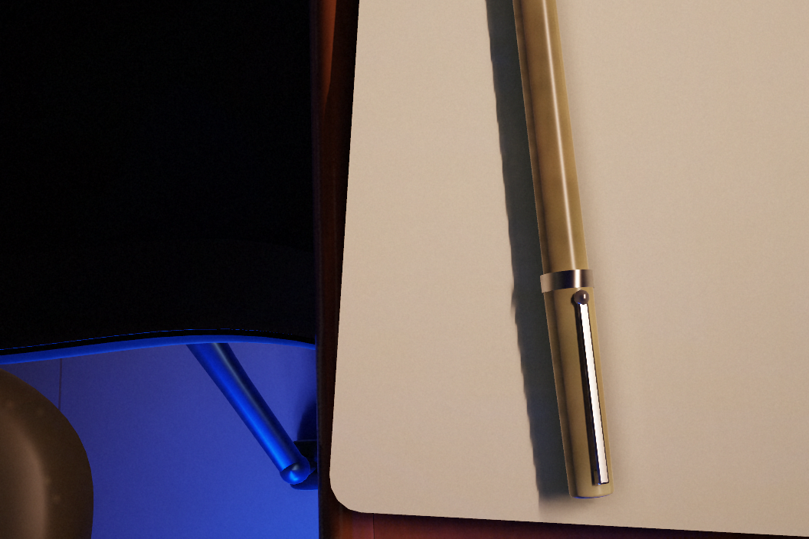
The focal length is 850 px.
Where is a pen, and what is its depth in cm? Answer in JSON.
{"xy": [574, 400], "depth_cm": 18.9}
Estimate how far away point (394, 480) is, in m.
0.20
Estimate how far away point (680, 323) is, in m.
0.20
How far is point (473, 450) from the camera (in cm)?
19.9
